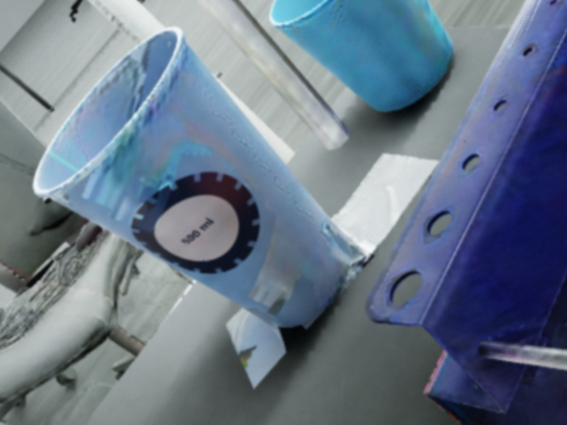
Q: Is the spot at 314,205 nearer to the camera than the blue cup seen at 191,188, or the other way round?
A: the blue cup seen at 191,188
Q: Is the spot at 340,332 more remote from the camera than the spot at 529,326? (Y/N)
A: Y
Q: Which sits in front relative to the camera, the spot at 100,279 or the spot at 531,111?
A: the spot at 531,111
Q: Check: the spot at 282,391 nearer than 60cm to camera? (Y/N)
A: Y
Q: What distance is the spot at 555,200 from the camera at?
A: approximately 22.9cm
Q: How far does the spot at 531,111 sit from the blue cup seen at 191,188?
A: approximately 14.1cm
